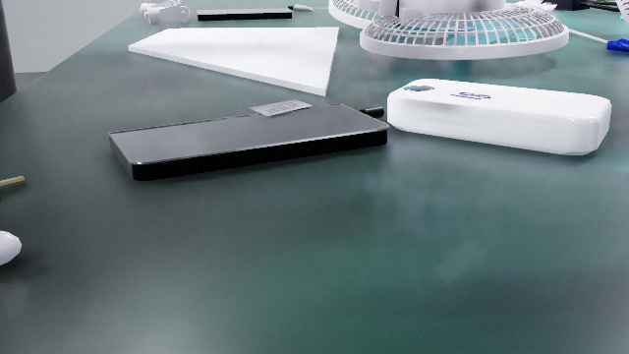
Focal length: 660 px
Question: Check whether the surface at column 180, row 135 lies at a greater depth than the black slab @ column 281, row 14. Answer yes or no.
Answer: No.

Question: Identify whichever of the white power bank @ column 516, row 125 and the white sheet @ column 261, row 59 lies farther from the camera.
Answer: white sheet

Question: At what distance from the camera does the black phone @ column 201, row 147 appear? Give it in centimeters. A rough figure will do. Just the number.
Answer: 37

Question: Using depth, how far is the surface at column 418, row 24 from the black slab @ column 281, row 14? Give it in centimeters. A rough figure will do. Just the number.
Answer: 53

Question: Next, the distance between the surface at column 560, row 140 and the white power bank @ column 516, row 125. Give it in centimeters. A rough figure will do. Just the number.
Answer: 3

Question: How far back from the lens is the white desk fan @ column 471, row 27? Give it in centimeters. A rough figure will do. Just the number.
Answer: 71

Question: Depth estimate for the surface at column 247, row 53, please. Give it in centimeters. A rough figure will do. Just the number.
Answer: 73

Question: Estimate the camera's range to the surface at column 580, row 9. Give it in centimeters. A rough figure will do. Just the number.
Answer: 117

